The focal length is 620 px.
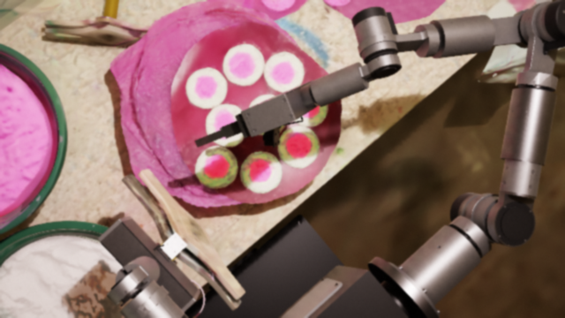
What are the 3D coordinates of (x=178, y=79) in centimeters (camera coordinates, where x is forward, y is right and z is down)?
(123.7, -20.6, -15.7)

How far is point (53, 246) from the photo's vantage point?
1149 millimetres

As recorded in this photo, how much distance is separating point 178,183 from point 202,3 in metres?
0.372

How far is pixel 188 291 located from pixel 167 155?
393mm

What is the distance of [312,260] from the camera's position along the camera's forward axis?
5.931ft

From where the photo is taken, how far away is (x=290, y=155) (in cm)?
124.6

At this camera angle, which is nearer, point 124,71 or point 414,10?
point 124,71

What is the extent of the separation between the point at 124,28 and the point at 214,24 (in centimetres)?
18.3

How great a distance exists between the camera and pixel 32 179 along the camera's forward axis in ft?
3.881

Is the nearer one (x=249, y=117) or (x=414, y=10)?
(x=249, y=117)

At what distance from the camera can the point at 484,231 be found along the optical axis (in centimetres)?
99.6

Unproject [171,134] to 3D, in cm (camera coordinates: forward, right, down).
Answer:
(122.9, -21.8, -4.8)

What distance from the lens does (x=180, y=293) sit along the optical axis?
887 millimetres

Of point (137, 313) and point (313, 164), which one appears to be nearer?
point (137, 313)

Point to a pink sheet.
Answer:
(184, 37)

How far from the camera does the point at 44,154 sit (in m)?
1.185

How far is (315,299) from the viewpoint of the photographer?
98.5 centimetres

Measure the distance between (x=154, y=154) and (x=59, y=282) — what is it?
0.294 m
